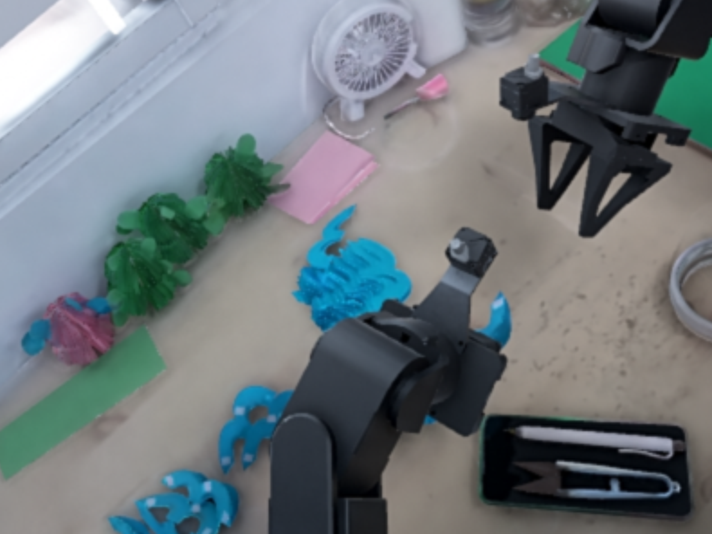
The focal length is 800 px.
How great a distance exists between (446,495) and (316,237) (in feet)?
1.043

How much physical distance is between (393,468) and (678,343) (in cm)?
27.6

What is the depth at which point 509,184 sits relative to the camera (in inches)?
33.90

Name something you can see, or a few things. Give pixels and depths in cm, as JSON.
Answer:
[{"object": "green ornament", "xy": [240, 175], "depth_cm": 87.5}, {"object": "white pen", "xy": [588, 437], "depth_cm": 69.5}]

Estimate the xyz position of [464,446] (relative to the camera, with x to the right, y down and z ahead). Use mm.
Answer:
(97, 163, 743)

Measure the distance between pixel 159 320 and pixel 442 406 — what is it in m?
0.430

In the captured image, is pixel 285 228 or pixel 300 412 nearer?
pixel 300 412

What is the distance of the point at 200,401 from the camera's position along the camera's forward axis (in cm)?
84.1

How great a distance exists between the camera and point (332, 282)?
850 millimetres

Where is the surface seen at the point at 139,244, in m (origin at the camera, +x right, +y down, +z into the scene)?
(-0.237, -0.024, 0.853)

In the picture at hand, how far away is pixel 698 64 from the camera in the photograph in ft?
2.816

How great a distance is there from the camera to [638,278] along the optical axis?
77.4 centimetres

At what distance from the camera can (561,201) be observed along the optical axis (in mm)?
835

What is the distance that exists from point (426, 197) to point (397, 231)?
0.166 feet

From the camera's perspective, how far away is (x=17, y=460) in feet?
2.846

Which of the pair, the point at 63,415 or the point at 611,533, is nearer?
the point at 611,533

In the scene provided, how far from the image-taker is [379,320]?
22.18 inches

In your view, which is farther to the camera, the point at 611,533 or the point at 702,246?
the point at 702,246
